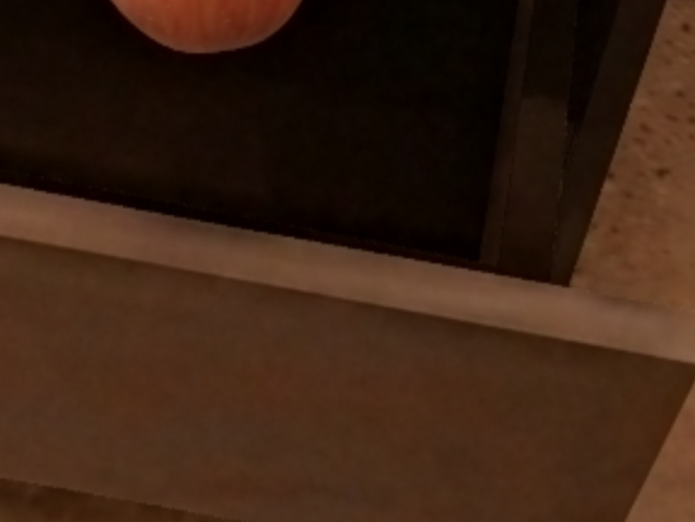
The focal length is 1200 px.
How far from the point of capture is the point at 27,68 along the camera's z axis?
0.553 meters

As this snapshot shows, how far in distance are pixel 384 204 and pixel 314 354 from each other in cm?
17.1

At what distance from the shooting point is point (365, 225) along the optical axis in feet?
1.673

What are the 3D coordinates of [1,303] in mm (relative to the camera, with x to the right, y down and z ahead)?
(-101, 12, 367)

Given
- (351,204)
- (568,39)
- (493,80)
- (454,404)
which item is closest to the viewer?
(454,404)

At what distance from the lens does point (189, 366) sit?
375 millimetres

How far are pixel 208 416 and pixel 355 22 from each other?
26.2 cm

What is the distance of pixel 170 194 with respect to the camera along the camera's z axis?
0.513 meters

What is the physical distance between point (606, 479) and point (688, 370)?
6.6 cm

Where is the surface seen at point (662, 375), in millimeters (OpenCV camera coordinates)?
(89, 33, 334)

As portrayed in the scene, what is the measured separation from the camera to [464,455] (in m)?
0.386

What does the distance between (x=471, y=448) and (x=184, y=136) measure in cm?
22.0

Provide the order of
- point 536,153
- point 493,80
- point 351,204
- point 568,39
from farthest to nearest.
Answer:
point 493,80 > point 351,204 > point 568,39 > point 536,153

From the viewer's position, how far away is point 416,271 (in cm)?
34.2

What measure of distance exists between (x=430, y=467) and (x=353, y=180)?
167 millimetres

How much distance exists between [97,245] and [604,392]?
0.149 meters

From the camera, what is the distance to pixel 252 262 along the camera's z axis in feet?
1.119

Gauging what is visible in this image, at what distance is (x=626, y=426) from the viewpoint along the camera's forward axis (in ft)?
1.171

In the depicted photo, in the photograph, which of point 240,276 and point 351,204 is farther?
point 351,204

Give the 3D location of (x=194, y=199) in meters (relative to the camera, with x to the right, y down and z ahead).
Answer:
(-0.063, -0.026, 0.512)

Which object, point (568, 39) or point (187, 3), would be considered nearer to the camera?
point (187, 3)

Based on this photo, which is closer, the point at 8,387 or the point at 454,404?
the point at 454,404

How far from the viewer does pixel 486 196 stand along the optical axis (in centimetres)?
52.6
